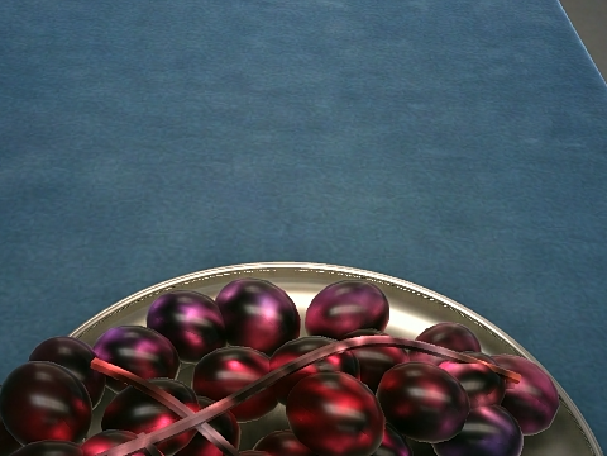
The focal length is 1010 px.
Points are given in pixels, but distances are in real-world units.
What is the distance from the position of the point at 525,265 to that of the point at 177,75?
14.5 centimetres

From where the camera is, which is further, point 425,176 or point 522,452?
point 425,176

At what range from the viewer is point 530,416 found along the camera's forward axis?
22.7 centimetres

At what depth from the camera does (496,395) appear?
8.76 inches

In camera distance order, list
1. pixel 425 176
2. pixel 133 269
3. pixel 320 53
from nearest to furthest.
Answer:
pixel 133 269 → pixel 425 176 → pixel 320 53

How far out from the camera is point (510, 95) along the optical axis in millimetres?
374

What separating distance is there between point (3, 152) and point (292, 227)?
95mm

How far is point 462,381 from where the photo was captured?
22.0cm

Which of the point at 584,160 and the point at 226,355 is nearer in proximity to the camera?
the point at 226,355

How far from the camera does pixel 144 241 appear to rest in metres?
0.292

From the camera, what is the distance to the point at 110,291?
0.275 metres

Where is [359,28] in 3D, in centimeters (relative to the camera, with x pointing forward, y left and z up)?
(40.4, -2.2, 7.9)

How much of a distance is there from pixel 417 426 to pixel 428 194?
12.1cm

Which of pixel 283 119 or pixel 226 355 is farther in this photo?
pixel 283 119

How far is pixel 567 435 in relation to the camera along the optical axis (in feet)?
0.785

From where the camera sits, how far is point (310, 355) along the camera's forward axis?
20.6 cm

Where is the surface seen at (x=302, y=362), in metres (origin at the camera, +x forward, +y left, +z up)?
(0.204, 0.000, -0.027)

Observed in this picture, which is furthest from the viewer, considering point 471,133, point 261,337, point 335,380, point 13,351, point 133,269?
point 471,133

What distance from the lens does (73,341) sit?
22.1cm

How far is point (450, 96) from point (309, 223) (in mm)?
95

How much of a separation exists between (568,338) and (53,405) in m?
0.147

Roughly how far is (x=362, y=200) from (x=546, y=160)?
7.1 centimetres

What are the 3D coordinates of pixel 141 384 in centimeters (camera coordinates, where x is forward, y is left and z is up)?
(18.7, 3.0, -2.9)
